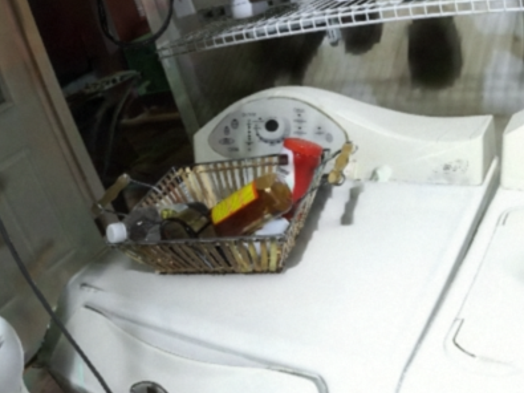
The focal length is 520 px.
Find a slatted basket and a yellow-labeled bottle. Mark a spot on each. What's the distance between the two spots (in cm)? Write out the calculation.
Slatted basket: at (267, 264), depth: about 79.3 cm
Yellow-labeled bottle: at (262, 201), depth: about 77.8 cm
Difference across the image: about 9.7 cm
Depth difference = 79.3 - 77.8 = 1.5 cm
Distance = sqrt(difference across the image^2 + depth difference^2) = sqrt(9.7^2 + 1.5^2) = 9.8 cm
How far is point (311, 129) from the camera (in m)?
1.00
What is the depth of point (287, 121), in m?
1.03
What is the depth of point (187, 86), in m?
1.50
